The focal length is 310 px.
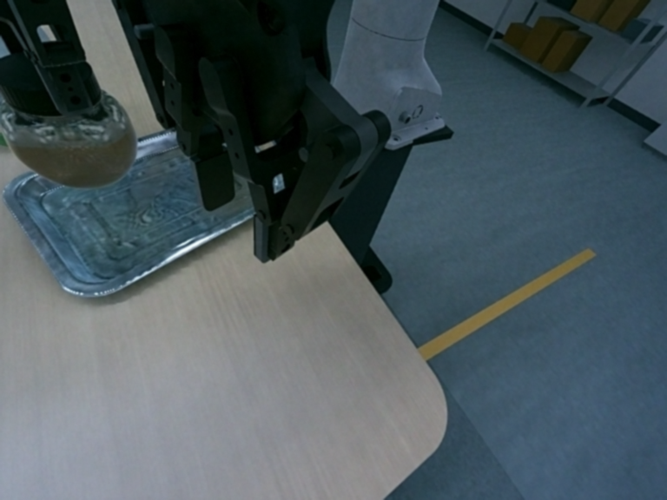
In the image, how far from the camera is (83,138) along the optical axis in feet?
0.829

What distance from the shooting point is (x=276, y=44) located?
0.088 m

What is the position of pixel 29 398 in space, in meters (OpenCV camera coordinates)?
(-0.219, 0.108, 0.225)

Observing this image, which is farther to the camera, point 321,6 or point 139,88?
point 139,88

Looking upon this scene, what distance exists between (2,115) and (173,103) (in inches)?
8.43

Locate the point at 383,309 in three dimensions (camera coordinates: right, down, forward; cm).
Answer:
(5.2, 6.2, 32.4)

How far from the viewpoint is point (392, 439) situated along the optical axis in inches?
9.91

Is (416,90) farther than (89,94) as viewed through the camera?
Yes

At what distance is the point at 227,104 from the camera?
10.4 cm

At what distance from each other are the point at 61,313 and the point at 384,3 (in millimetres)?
471

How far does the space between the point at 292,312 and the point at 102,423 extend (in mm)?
162

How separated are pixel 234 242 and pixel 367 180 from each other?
310 mm

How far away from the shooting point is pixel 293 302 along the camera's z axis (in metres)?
0.310

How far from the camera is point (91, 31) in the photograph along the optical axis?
56.4 centimetres

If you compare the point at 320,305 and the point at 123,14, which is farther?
the point at 320,305

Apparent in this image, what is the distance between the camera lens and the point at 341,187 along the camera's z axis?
0.114m

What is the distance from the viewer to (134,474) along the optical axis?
0.211m

